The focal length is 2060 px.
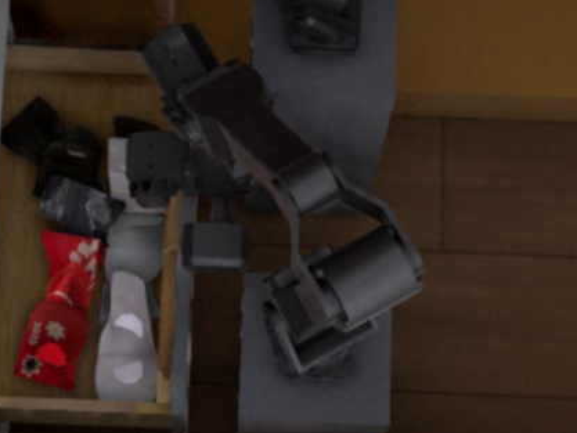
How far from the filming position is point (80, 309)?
2.042m

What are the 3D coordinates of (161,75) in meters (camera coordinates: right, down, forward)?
(-0.111, -0.123, 1.788)

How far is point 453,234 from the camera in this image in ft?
7.840

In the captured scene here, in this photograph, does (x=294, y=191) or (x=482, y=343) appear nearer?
(x=294, y=191)

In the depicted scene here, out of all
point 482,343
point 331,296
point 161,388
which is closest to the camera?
point 331,296

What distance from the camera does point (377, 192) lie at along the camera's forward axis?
240.0 centimetres

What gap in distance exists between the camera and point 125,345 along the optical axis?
2019 millimetres

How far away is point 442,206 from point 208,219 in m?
0.273

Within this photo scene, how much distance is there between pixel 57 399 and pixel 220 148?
38.7 cm

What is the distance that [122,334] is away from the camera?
201.9cm

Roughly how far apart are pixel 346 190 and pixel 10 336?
596mm

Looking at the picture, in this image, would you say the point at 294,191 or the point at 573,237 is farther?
the point at 573,237

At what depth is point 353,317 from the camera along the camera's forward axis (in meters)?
1.522

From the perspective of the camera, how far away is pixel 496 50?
236.0 cm

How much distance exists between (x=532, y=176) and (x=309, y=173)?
35.59 inches

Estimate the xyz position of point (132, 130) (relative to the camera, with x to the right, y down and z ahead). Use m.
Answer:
(-0.159, -0.087, 2.092)

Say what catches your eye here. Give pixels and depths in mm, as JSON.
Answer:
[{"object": "dark grey crumpled cloth", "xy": [89, 217], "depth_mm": 2025}, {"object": "black sock", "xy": [32, 119], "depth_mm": 2089}, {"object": "red patterned sock", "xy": [76, 278], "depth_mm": 2040}]

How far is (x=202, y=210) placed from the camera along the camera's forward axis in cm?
238.7
